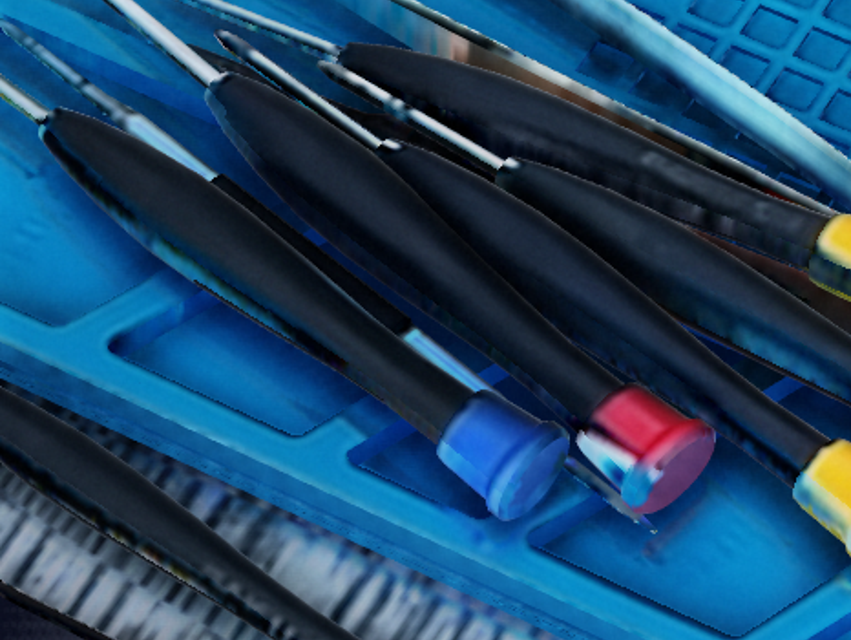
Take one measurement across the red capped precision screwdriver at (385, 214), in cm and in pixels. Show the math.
Physical size ~ 1.2 cm
Opposite edges: (350, 259), (408, 186)
Size in pixels = sqrt((408 - 350)**2 + (259 - 186)**2) = 93 px
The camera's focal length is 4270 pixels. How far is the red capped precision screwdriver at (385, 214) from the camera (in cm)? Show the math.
Distance = focal length * physical size / size in pixels = 4270 * 1.2 / 93 = 55.1 cm
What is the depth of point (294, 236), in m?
0.55
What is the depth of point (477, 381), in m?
0.53
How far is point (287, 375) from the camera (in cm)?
54.2
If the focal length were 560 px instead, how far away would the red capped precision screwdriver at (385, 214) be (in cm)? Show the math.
Distance = focal length * physical size / size in pixels = 560 * 1.2 / 93 = 7.2 cm
